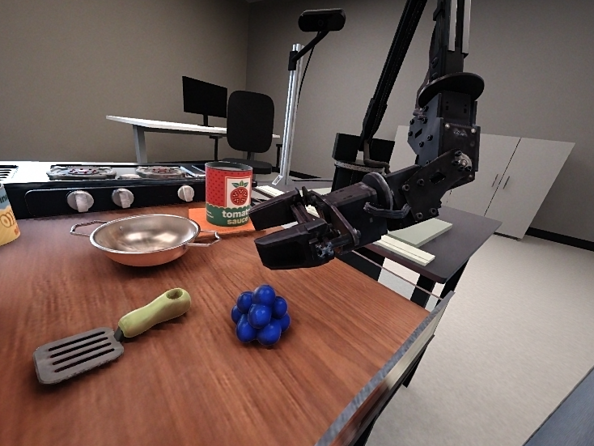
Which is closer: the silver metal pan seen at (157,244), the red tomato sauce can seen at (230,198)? The silver metal pan
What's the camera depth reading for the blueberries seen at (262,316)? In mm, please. About 161 mm
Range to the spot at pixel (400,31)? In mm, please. About 328 mm
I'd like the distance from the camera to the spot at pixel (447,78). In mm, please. About 197 mm
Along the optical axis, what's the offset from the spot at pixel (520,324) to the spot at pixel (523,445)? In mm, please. About -912 mm
